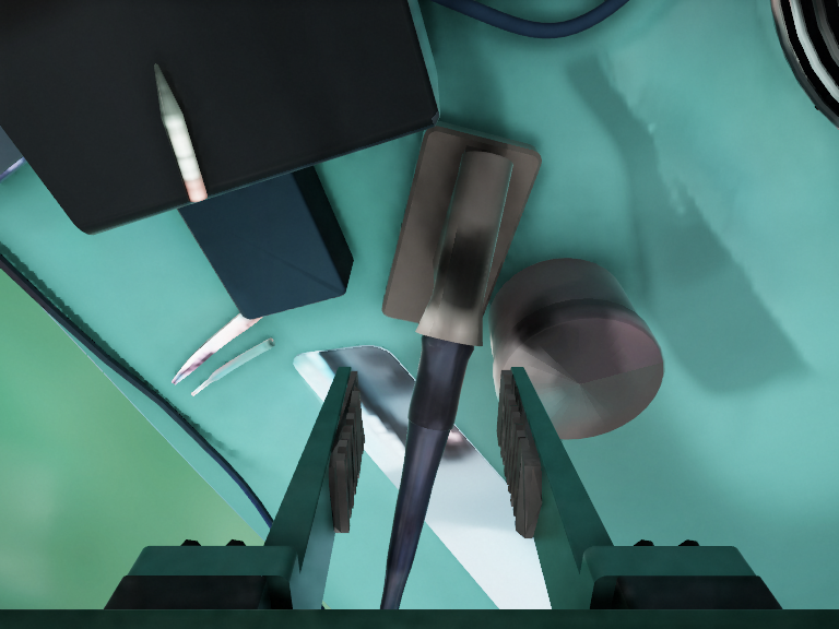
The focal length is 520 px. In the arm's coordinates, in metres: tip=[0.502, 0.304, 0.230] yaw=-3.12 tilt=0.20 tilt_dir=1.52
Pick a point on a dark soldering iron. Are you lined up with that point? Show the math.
Dark soldering iron: at (437, 426)
Going straight down, the gripper lands at: (430, 225)
Gap right in the image ≈ 0.004 m
Gap up in the image ≈ -0.057 m
Image right, in the arm's axes = (cos(yaw), sin(yaw)) = (cos(-3.12), sin(-3.12)) = (-1.000, -0.022)
Image up, in the arm's axes = (-sin(yaw), cos(yaw)) = (0.022, -1.000)
Move = gap right × image right + gap up × image up = 0.004 × (-1.000, -0.022) + (-0.057) × (0.022, -1.000) = (-0.005, 0.057) m
Target = tip + move = (0.502, 0.304) + (-0.005, 0.057) = (0.497, 0.361) m
Length of the move = √((-0.005)² + 0.057²) = 0.057 m
Lined up (within 0.02 m)? 0.057 ≥ 0.02, so no
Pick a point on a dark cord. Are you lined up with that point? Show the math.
Dark cord: at (86, 340)
Going straight down, the gripper lands at: (430, 225)
Gap right in the image ≈ -0.215 m
Gap up in the image ≈ -0.081 m
Image right, in the arm's axes = (cos(yaw), sin(yaw)) = (cos(-3.12), sin(-3.12)) = (-1.000, -0.022)
Image up, in the arm's axes = (-sin(yaw), cos(yaw)) = (0.022, -1.000)
Move = gap right × image right + gap up × image up = -0.215 × (-1.000, -0.022) + (-0.081) × (0.022, -1.000) = (0.213, 0.086) m
Target = tip + move = (0.502, 0.304) + (0.213, 0.086) = (0.715, 0.390) m
Length of the move = √(0.213² + 0.086²) = 0.230 m
Lined up (within 0.02 m)? 0.230 ≥ 0.02, so no
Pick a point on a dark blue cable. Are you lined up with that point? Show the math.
Dark blue cable: at (504, 20)
Going straight down, the gripper lands at: (430, 225)
Gap right in the image ≈ 0.030 m
Gap up in the image ≈ 0.095 m
Image right, in the arm's axes = (cos(yaw), sin(yaw)) = (cos(-3.12), sin(-3.12)) = (-1.000, -0.022)
Image up, in the arm's axes = (-sin(yaw), cos(yaw)) = (0.022, -1.000)
Move = gap right × image right + gap up × image up = 0.030 × (-1.000, -0.022) + 0.095 × (0.022, -1.000) = (-0.028, -0.096) m
Target = tip + move = (0.502, 0.304) + (-0.028, -0.096) = (0.474, 0.208) m
Length of the move = √((-0.028)² + (-0.096)²) = 0.100 m
Lined up (within 0.02 m)? 0.100 ≥ 0.02, so no
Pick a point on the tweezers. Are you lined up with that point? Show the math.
Tweezers: at (197, 360)
Going straight down, the gripper lands at: (430, 225)
Gap right in the image ≈ -0.150 m
Gap up in the image ≈ -0.100 m
Image right, in the arm's axes = (cos(yaw), sin(yaw)) = (cos(-3.12), sin(-3.12)) = (-1.000, -0.022)
Image up, in the arm's axes = (-sin(yaw), cos(yaw)) = (0.022, -1.000)
Move = gap right × image right + gap up × image up = -0.150 × (-1.000, -0.022) + (-0.100) × (0.022, -1.000) = (0.148, 0.103) m
Target = tip + move = (0.502, 0.304) + (0.148, 0.103) = (0.650, 0.407) m
Length of the move = √(0.148² + 0.103²) = 0.180 m
Lined up (within 0.02 m)? 0.180 ≥ 0.02, so no
